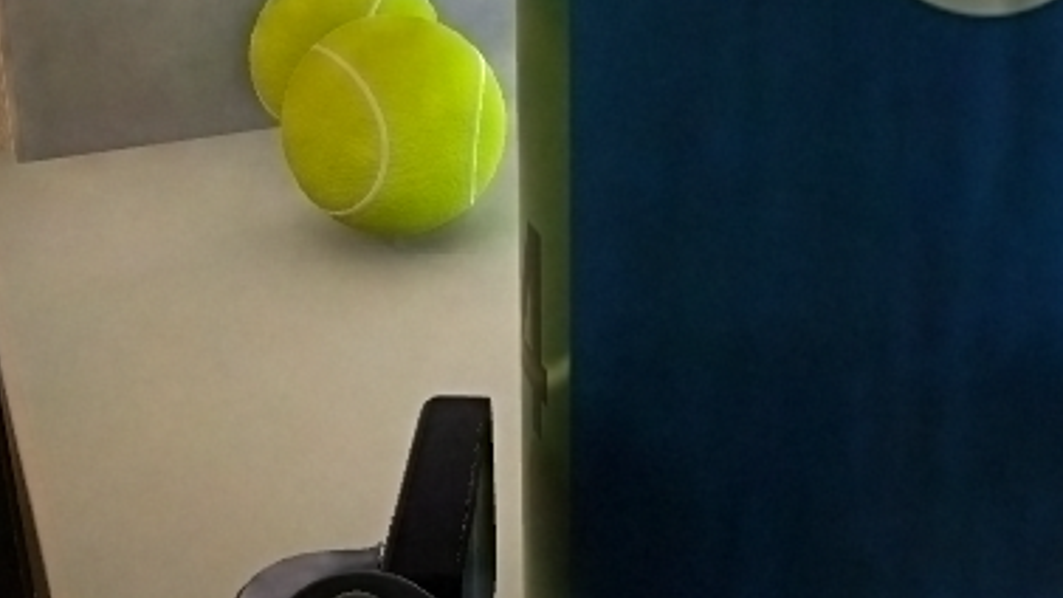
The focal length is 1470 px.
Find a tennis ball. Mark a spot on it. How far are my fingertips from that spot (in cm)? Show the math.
Where the fingertips would meet: at (884, 430), depth ≈ 16.9 cm
Tennis ball: at (359, 97), depth ≈ 39.5 cm
Ahead = object depth − fingertip depth = 39.5 − 16.9 = 22.6 cm
Right of the fingertips ≈ -10.3 cm
Down from the fingertips ≈ -4.0 cm
Distance = √(ahead² + right² + down²) = √(22.6² + (-10.3)² + (-4.0)²) = 25.2 cm
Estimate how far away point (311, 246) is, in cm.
41.9
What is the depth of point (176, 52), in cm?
49.6
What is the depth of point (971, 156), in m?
0.124
